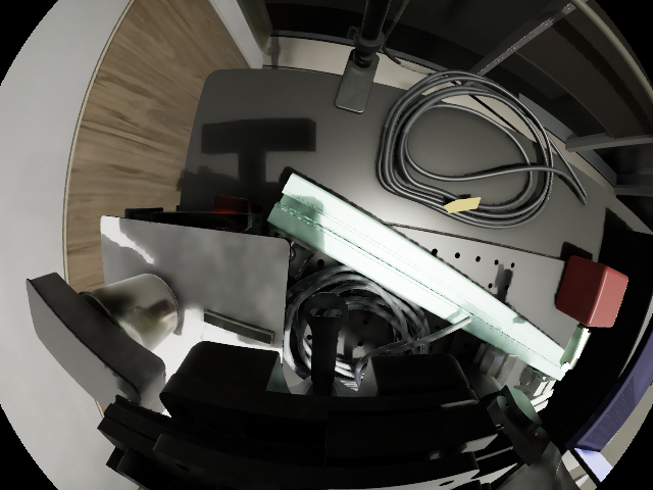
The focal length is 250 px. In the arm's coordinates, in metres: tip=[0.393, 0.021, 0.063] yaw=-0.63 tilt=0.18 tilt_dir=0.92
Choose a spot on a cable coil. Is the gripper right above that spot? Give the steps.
Cable coil: at (450, 209)
Where the gripper would land: (324, 322)
Error right in the picture ≈ 0.107 m
Error up in the picture ≈ 0.111 m
Picture right, in the arm's axes = (cos(yaw), sin(yaw)) = (cos(-0.63), sin(-0.63)) = (0.808, -0.589)
Picture up, in the arm's axes = (-sin(yaw), cos(yaw)) = (0.589, 0.808)
Move = error right × picture right + error up × picture up = 0.107 × (0.808, -0.589) + 0.111 × (0.589, 0.808) = (0.152, 0.027) m
New position = tip + move = (0.393, 0.021) + (0.152, 0.027) = (0.545, 0.048) m
Length of the move = √(0.152² + 0.027²) = 0.154 m
Lined up (within 0.02 m)? 0.154 ≥ 0.02, so no
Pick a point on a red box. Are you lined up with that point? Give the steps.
Red box: at (596, 296)
Where the gripper would land: (324, 322)
Error right in the picture ≈ 0.301 m
Error up in the picture ≈ 0.042 m
Picture right, in the arm's axes = (cos(yaw), sin(yaw)) = (cos(-0.63), sin(-0.63)) = (0.808, -0.589)
Picture up, in the arm's axes = (-sin(yaw), cos(yaw)) = (0.589, 0.808)
Move = error right × picture right + error up × picture up = 0.301 × (0.808, -0.589) + 0.042 × (0.589, 0.808) = (0.268, -0.143) m
New position = tip + move = (0.393, 0.021) + (0.268, -0.143) = (0.661, -0.122) m
Length of the move = √(0.268² + (-0.143)²) = 0.304 m
Lined up (within 0.02 m)? 0.304 ≥ 0.02, so no
